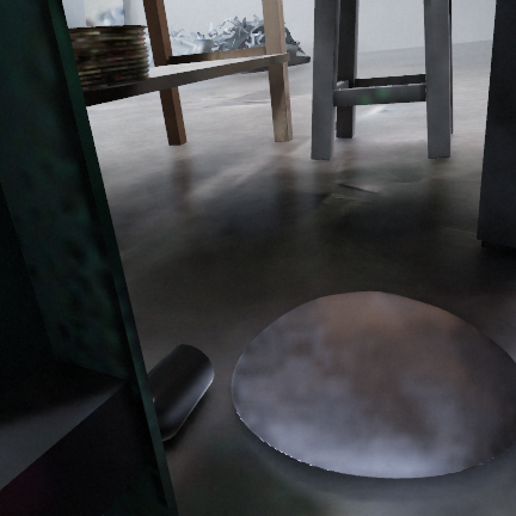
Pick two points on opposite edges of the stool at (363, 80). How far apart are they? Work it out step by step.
Actual size ~ 28.5 cm
Endpoints: (312, 80), (452, 80)
Size in pixels = 452 - 312 = 140 px
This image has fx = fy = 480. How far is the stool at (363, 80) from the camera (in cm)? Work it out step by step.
Distance = focal length * actual size / size in pixels = 480 * 28.5 / 140 = 97.7 cm
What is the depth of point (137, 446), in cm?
18.4
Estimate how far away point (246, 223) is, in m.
0.769
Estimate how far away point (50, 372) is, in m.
0.186
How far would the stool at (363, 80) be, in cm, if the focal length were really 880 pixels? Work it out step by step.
Distance = focal length * actual size / size in pixels = 880 * 28.5 / 140 = 179.1 cm
